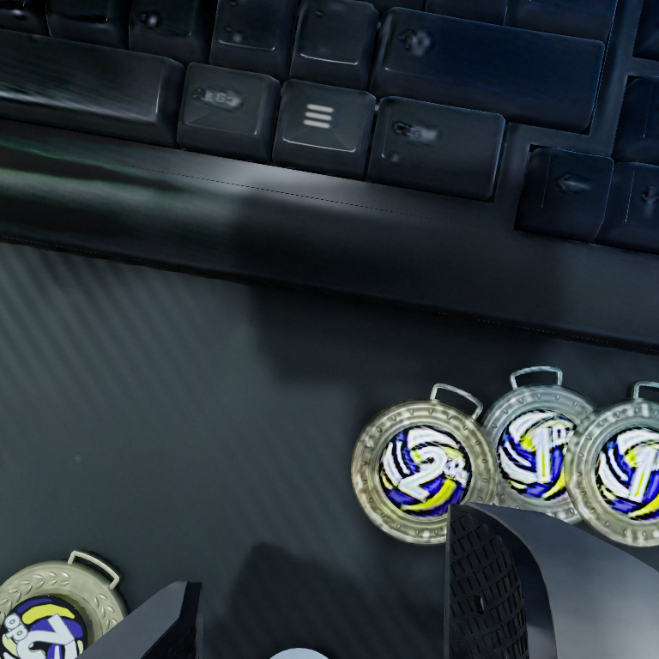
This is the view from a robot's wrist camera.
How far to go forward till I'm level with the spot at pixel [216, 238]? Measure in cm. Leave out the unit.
2.4

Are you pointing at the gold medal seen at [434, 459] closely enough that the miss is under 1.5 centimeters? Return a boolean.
False

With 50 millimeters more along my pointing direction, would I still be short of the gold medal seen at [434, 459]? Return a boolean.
False

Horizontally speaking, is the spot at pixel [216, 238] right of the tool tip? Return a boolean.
False

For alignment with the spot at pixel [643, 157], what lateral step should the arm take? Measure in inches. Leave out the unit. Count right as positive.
2.9

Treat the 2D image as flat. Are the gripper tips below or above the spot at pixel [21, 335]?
Below

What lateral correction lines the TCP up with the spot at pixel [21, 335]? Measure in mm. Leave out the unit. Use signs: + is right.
-79

